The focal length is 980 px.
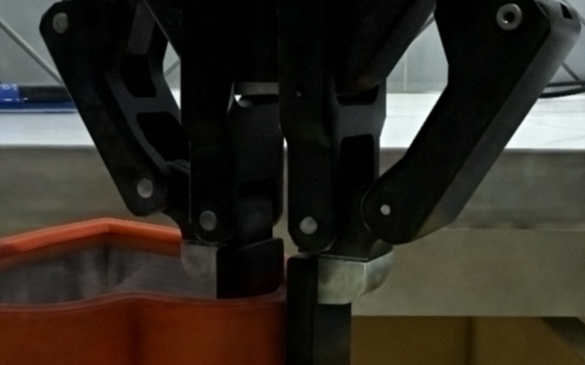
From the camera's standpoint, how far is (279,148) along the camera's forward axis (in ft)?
0.807

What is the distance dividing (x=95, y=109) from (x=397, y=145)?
0.512 ft

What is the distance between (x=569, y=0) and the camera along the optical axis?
0.989m

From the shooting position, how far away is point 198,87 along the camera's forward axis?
22.4cm

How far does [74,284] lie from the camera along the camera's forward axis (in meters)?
0.303

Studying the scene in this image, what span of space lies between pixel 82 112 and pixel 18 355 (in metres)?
0.065

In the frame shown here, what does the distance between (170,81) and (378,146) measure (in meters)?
0.773

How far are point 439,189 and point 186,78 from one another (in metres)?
0.063

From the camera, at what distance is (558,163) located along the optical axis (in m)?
0.366

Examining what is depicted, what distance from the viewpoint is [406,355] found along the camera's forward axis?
592mm

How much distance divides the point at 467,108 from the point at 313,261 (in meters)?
0.051

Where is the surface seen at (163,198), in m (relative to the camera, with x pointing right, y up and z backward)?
(-0.031, -0.004, -0.236)

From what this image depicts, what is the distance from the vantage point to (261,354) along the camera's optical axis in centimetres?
22.5

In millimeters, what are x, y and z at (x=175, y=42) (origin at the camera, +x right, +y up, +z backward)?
(-28, 33, -233)

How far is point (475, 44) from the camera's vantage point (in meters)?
0.196

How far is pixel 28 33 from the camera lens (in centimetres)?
97.9

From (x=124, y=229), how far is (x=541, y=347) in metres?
0.226

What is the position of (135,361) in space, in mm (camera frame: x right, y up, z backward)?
(-36, -41, -226)
